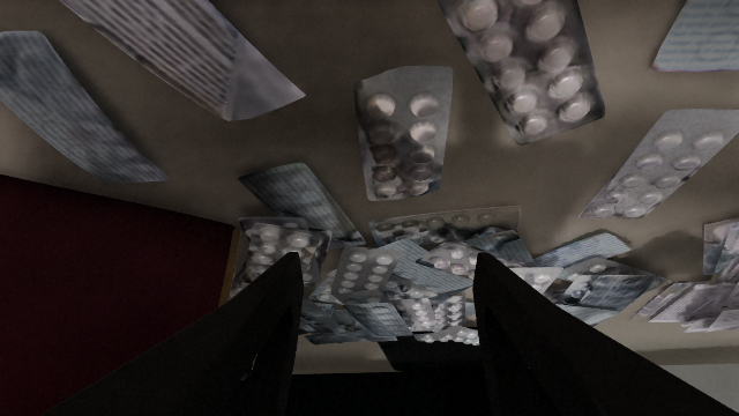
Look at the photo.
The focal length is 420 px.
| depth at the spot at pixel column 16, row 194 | 19.0 centimeters |
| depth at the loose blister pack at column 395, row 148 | 17.3 centimeters |
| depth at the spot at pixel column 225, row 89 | 14.6 centimeters |
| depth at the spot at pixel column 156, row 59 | 13.4 centimeters |
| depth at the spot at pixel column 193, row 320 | 19.5 centimeters |
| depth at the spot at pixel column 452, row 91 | 14.7 centimeters |
